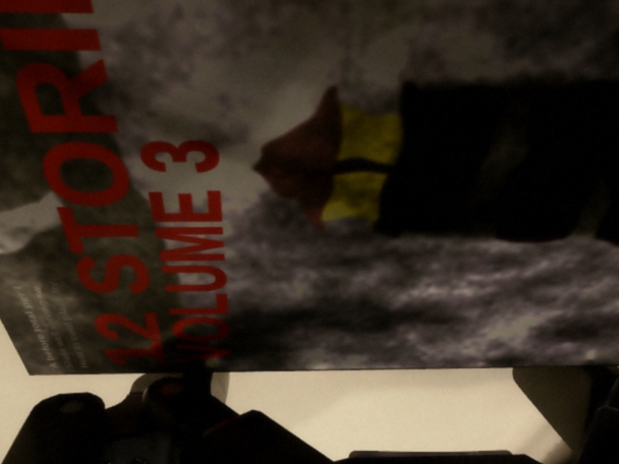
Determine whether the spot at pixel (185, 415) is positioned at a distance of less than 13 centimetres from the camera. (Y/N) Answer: Y
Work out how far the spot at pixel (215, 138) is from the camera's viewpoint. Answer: 7.9 centimetres
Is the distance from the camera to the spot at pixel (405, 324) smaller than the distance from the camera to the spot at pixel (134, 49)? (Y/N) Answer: N
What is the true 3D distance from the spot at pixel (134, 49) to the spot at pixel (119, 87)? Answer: 0.6 centimetres
